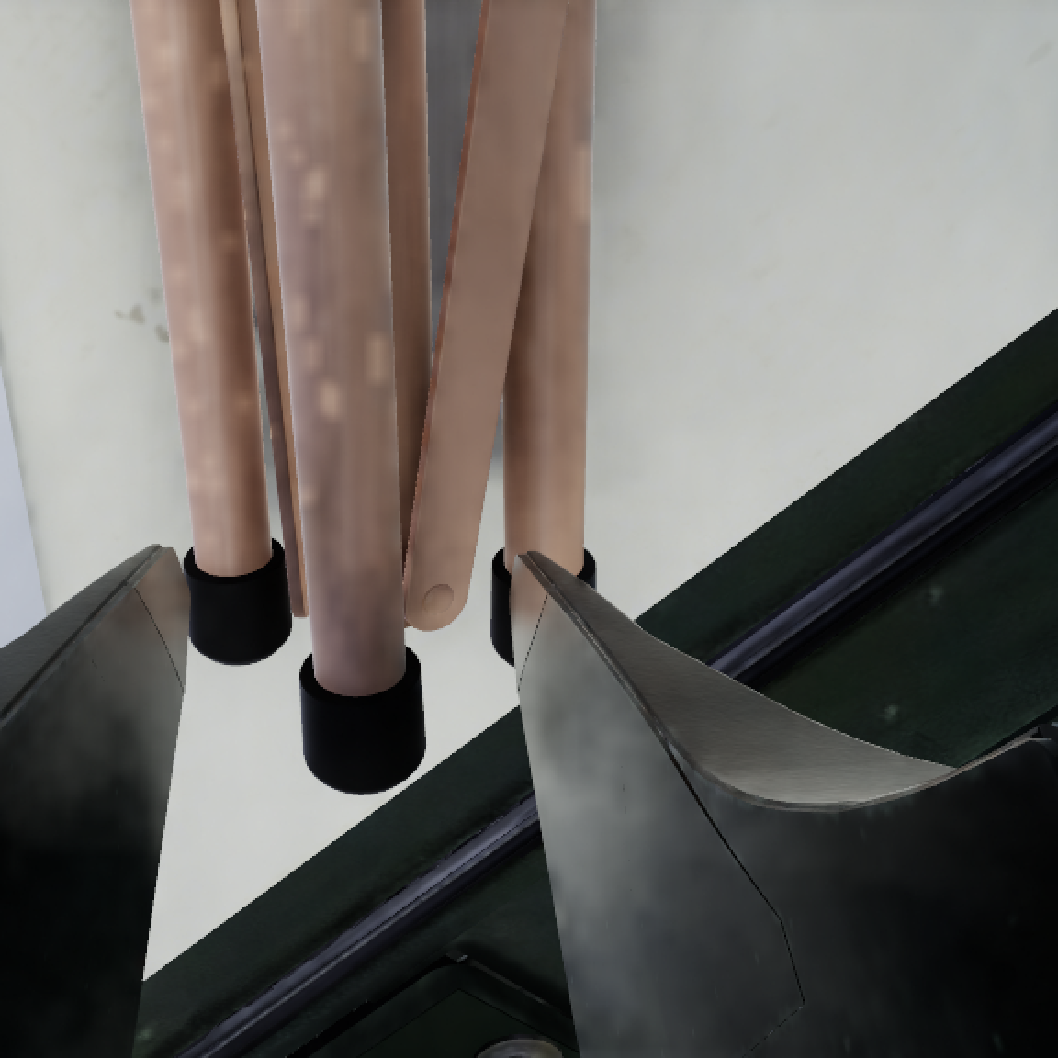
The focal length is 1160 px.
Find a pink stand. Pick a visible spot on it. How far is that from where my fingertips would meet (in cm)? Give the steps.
Where the fingertips would meet: pixel (338, 545), depth ≈ 14.5 cm
Pink stand: pixel (230, 114), depth ≈ 15.8 cm
Forward = object depth − fingertip depth = 15.8 − 14.5 = 1.3 cm
Right of the fingertips ≈ -1.6 cm
Down from the fingertips ≈ -5.9 cm
Straight-line distance = √(forward² + right² + down²) = √(1.3² + (-1.6)² + (-5.9)²) = 6.2 cm
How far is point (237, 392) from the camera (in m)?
0.17
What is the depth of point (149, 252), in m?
0.20
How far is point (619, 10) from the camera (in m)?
0.18
